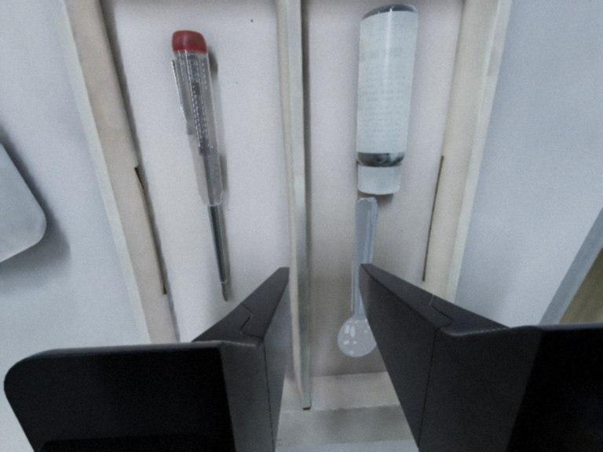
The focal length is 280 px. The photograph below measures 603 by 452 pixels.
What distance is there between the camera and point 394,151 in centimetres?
13.0

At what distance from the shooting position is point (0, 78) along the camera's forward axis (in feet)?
0.443

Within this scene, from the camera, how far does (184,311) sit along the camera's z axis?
185 mm

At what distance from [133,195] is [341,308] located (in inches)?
5.58

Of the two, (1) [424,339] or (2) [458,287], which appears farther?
(2) [458,287]

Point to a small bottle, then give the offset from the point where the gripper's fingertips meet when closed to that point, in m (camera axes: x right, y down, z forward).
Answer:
(385,114), offset (0.028, -0.070, 0.012)

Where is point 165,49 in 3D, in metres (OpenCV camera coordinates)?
(-0.064, -0.084, 0.133)

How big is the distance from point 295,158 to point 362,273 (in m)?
0.061

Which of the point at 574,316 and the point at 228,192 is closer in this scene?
the point at 228,192

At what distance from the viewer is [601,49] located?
144mm

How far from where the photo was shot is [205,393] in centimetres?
3.8

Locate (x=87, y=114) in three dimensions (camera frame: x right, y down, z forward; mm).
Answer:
(-90, -47, 118)

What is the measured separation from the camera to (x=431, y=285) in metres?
0.175

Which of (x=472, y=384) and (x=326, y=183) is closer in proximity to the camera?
(x=472, y=384)

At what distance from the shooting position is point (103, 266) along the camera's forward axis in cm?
17.3

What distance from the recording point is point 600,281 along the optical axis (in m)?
1.087

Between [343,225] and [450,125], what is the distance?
7.8 cm

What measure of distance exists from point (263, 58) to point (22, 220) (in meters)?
0.146
